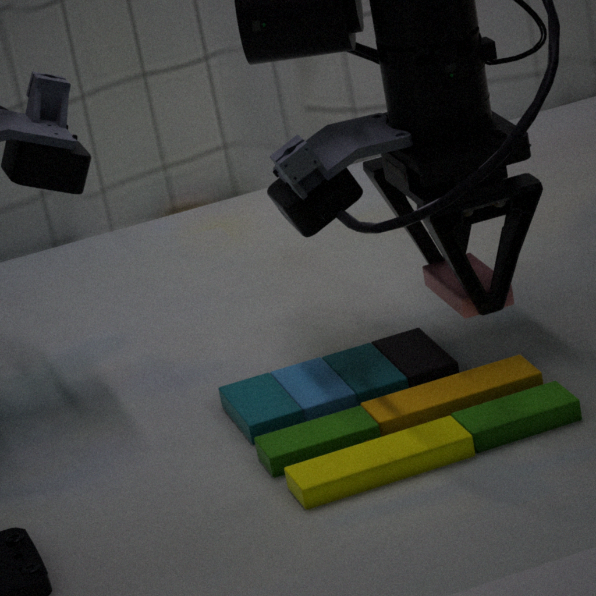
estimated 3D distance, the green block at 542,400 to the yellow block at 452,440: 0.2 feet
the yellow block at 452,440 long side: 0.3 feet
